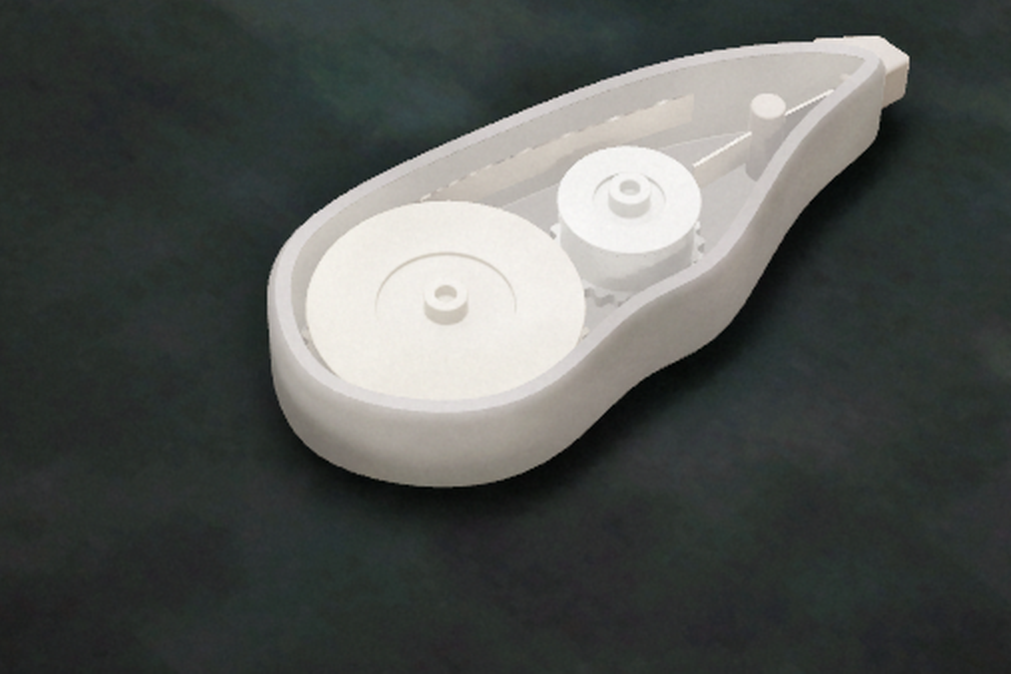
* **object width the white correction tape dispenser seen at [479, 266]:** 37 millimetres
